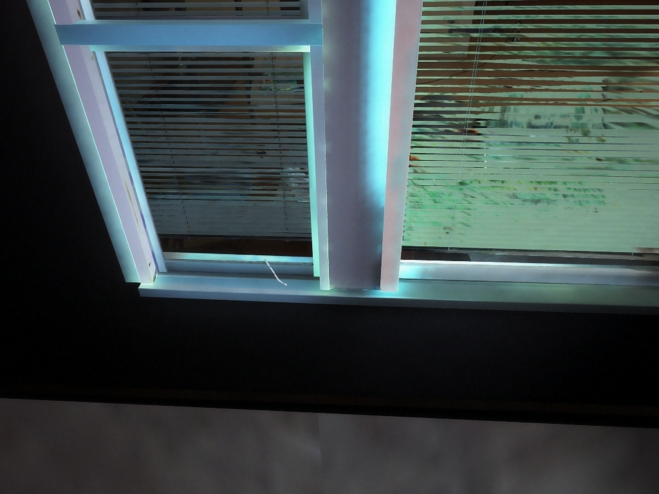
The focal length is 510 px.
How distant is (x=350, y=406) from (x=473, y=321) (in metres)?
0.612

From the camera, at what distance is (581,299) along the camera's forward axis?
1.488 meters

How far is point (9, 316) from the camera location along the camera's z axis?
5.650ft

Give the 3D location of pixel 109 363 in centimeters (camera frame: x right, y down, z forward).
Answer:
(-79.8, 42.4, 184.3)

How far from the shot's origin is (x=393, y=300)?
4.981ft

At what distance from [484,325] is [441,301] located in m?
0.198

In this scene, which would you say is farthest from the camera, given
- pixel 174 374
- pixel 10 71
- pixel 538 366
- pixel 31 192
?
pixel 174 374

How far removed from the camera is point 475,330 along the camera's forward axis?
5.295 feet

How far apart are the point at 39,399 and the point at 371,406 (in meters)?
1.308

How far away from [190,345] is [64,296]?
431 mm

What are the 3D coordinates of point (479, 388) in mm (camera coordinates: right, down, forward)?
(530, 501, 1790)

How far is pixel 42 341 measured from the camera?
1790 mm

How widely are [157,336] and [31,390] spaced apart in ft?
2.047

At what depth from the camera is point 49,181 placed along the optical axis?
1374mm

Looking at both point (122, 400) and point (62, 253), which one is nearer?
point (62, 253)

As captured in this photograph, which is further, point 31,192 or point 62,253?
point 62,253

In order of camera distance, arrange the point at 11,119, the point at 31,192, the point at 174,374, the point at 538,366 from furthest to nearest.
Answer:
the point at 174,374 → the point at 538,366 → the point at 31,192 → the point at 11,119

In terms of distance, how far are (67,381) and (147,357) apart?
1.249 ft

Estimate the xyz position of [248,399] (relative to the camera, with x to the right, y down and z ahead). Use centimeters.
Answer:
(-29.9, 56.0, 186.6)

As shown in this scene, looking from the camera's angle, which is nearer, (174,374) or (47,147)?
(47,147)

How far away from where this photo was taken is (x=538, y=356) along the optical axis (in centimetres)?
166.7

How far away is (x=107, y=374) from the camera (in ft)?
6.172

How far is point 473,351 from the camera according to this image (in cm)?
167.5
